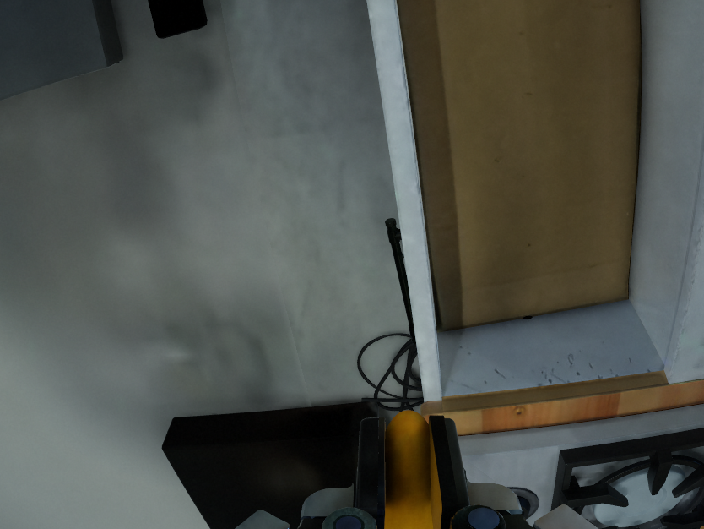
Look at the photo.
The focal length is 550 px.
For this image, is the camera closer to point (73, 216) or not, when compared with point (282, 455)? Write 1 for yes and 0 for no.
1
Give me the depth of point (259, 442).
1.072 meters.
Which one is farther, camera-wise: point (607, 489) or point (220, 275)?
Probably point (220, 275).
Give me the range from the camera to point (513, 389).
It's about 0.325 meters away.
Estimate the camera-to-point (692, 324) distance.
Looks like 0.277 meters.
